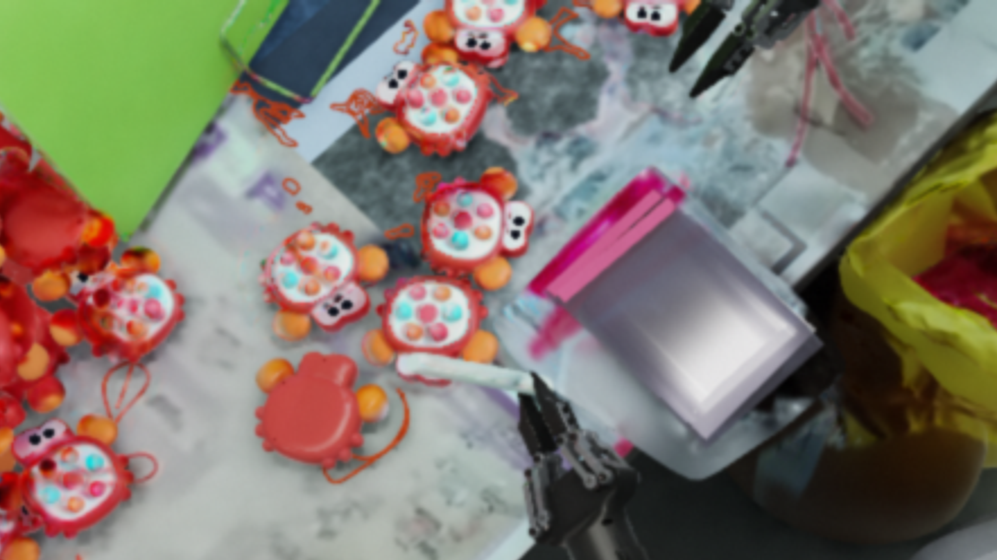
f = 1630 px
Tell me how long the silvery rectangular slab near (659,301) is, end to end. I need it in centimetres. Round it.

18

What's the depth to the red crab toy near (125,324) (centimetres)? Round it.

138

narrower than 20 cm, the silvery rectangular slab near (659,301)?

Yes

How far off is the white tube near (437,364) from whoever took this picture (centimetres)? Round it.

115

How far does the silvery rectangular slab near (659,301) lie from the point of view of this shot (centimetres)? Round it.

135

